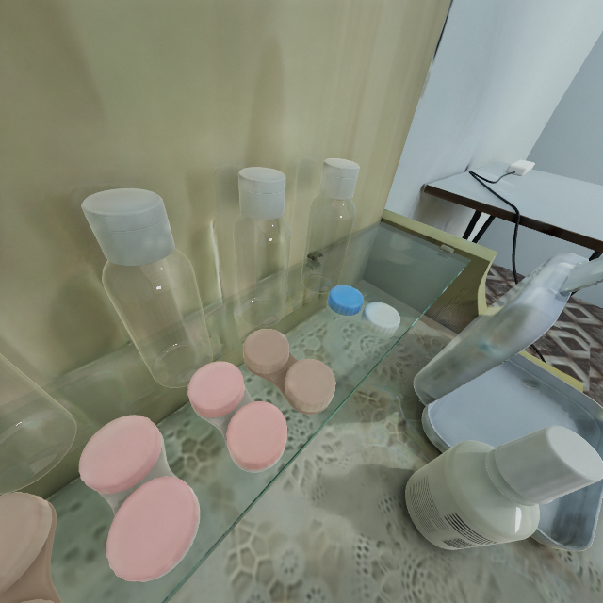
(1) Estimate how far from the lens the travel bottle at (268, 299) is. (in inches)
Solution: 5.9
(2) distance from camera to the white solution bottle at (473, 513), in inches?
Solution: 4.9
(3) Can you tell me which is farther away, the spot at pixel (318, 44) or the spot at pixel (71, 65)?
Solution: spot at pixel (318, 44)
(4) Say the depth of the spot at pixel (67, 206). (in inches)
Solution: 3.8
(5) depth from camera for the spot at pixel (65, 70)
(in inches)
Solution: 3.2
